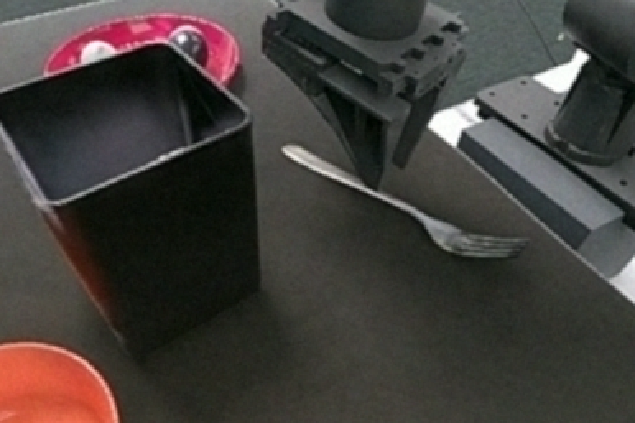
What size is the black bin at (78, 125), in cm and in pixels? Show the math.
Actual span ≈ 15.7 cm
Opposite edges: (87, 61), (226, 309)
Apparent span = √((226 − 87)² + (309 − 61)²) = 284 px
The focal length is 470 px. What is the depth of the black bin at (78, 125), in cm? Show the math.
Distance = focal length × actual span ÷ apparent span = 470 × 15.7 ÷ 284 = 26.0 cm
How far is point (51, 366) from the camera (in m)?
0.241
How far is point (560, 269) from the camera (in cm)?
31.8
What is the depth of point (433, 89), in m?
0.293
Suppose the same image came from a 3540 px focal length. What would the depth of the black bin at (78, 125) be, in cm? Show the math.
Distance = focal length × actual span ÷ apparent span = 3540 × 15.7 ÷ 284 = 195.7 cm
